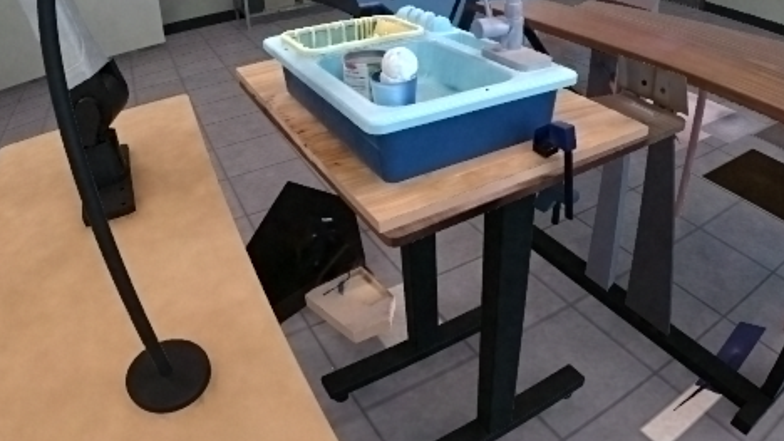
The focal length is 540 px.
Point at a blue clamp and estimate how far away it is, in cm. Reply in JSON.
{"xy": [546, 198], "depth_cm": 63.2}
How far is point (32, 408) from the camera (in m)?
0.311
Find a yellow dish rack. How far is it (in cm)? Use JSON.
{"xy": [392, 31], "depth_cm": 79.3}
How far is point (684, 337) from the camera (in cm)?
122.1
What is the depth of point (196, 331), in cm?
40.5
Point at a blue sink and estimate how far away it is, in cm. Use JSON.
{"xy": [436, 131], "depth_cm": 55.2}
